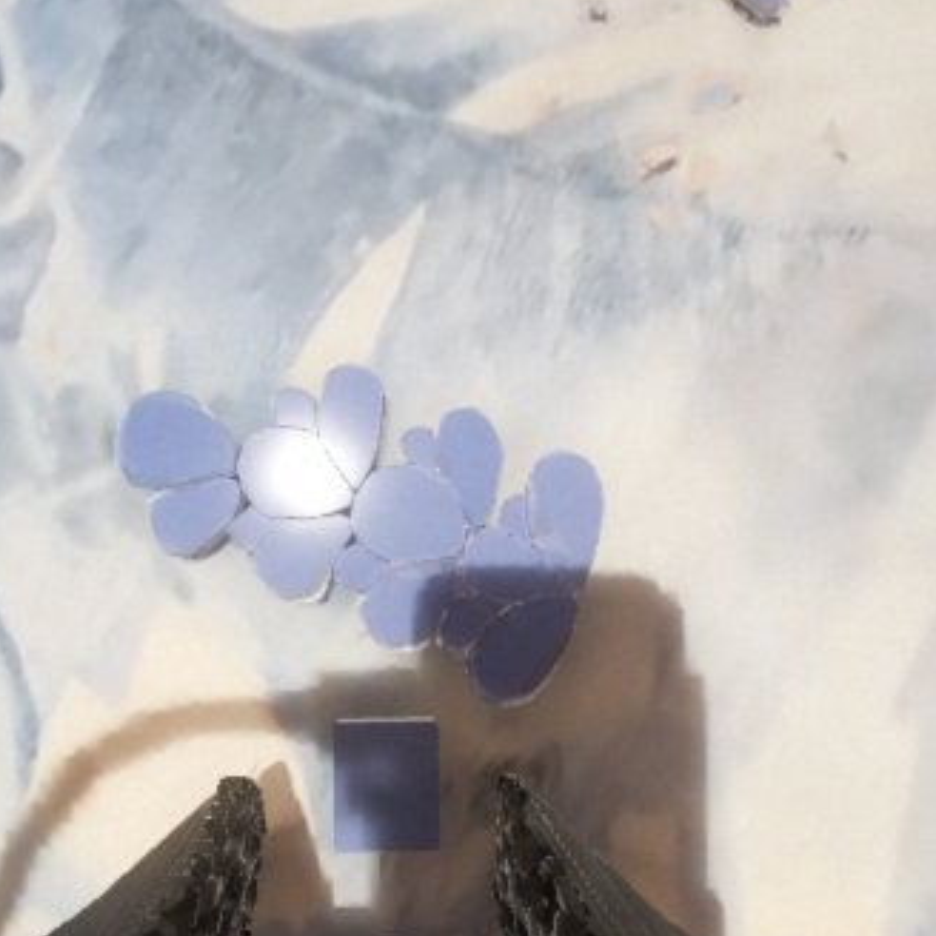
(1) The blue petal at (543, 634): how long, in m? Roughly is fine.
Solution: 0.02 m end to end.
